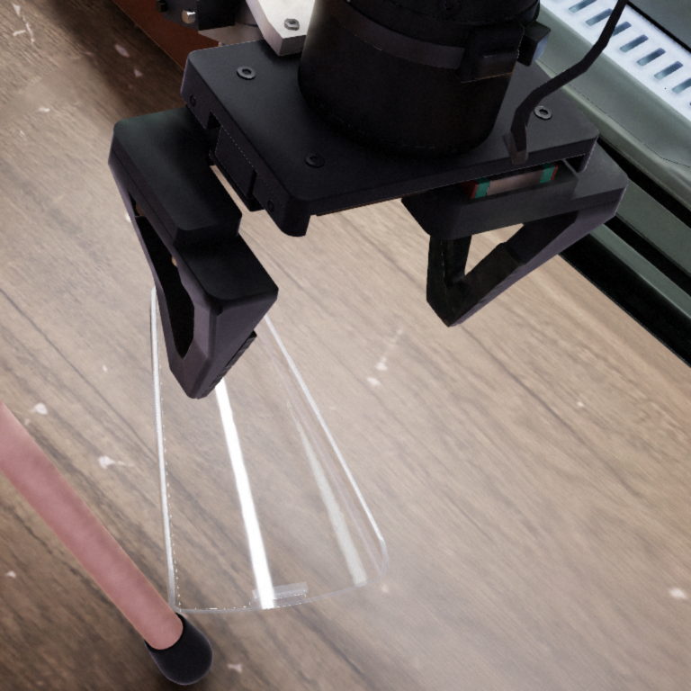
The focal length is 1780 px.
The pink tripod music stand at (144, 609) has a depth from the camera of 56 centimetres.
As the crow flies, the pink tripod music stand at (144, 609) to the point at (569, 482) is 19 centimetres.
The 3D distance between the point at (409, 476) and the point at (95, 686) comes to 14 centimetres.
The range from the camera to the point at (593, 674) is 62 centimetres.
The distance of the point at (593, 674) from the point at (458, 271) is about 15 centimetres.
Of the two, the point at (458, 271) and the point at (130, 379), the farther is the point at (130, 379).
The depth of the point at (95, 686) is 59 centimetres.
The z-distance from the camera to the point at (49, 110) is 75 centimetres.
